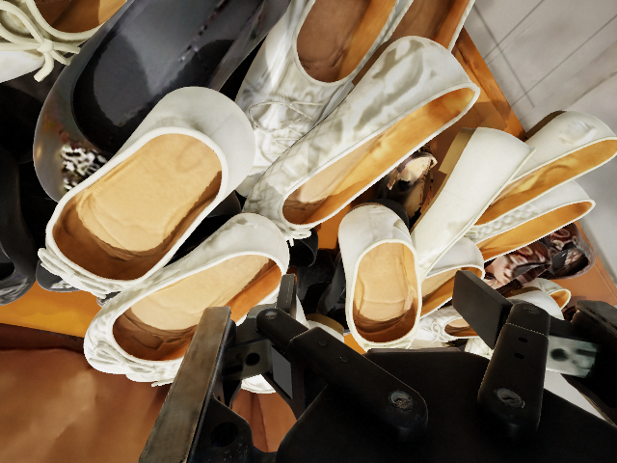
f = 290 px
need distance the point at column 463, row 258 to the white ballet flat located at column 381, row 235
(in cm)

20.2 centimeters

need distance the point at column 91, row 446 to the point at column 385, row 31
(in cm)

66.4 centimeters

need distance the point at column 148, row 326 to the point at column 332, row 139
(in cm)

25.5 centimeters

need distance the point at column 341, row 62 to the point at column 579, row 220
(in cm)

110.4 centimeters

